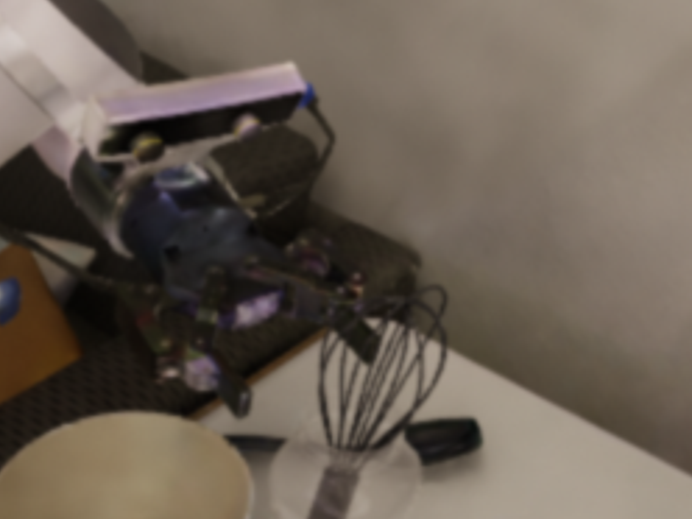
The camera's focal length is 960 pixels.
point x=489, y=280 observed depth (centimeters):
108.7
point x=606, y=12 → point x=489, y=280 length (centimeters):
33.7
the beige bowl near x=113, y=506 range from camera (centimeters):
64.4
